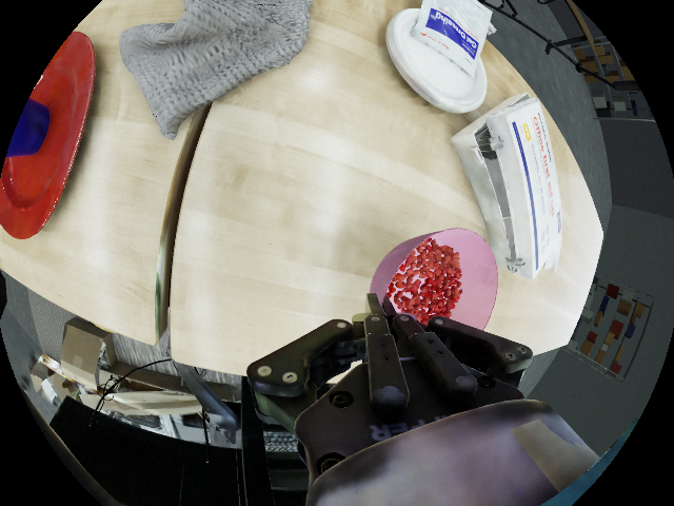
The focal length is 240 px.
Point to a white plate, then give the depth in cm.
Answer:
(458, 95), 22.4 cm

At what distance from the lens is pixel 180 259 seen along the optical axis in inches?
7.72

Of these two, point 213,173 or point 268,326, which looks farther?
point 268,326

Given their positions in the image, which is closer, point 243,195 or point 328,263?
point 243,195

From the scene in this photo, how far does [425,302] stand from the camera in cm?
19.6

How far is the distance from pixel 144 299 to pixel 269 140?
20.8 cm

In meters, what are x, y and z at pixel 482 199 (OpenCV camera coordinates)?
(0.194, -0.071, 0.270)

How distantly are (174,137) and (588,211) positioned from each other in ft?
3.520

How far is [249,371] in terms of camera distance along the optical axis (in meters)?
0.075

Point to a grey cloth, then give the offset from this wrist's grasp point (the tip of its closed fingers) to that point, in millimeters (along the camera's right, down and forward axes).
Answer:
[160,69], offset (-185, -203, -41)

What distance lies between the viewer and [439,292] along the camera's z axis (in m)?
0.201

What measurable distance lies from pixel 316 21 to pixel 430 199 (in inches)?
9.74

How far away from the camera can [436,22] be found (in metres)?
0.174

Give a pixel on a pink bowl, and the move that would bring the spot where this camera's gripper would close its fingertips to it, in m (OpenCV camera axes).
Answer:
(472, 300), offset (0.101, 0.007, 0.031)

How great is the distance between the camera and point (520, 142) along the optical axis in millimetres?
190

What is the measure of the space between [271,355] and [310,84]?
23.1 centimetres

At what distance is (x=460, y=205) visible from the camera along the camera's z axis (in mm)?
278

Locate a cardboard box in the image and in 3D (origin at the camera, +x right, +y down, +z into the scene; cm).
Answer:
(87, 349), at (-142.7, 55.2, 73.5)

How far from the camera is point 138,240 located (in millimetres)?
177

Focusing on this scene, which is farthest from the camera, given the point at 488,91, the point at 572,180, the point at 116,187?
the point at 572,180

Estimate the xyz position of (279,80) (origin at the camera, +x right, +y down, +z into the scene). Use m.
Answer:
(-0.055, -0.165, 0.182)
